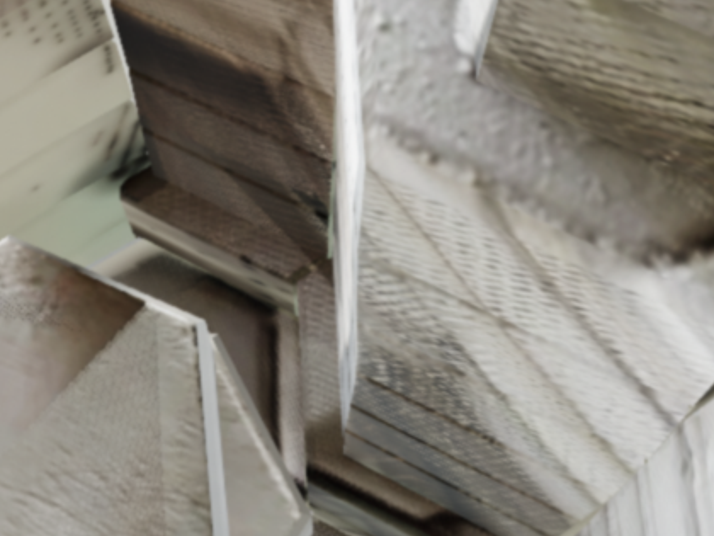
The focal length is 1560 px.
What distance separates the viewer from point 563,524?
718mm

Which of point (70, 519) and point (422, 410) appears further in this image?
point (70, 519)

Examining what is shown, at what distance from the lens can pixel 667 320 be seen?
1.416 ft

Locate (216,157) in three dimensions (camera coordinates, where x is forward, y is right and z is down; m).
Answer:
(0.817, -0.073, -0.058)

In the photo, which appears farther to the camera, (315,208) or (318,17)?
(315,208)

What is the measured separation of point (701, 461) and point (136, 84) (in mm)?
392

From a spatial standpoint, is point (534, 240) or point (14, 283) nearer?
point (534, 240)

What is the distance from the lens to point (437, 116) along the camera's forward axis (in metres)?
0.432

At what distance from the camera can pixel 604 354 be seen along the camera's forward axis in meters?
0.476

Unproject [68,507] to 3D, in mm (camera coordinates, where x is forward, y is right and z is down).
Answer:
(760, -141, 118)

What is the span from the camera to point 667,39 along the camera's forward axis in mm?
371

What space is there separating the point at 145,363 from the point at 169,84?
14.1cm

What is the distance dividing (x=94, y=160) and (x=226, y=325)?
0.483 ft

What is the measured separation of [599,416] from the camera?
1.738 feet

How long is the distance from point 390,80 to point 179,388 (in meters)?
0.375

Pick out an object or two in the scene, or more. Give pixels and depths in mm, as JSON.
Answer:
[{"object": "hexagonal block", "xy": [77, 427], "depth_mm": 773}, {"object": "stone column", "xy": [538, 240], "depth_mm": 426}]

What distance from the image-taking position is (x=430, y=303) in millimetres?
507

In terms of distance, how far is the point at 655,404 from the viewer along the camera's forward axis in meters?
0.494
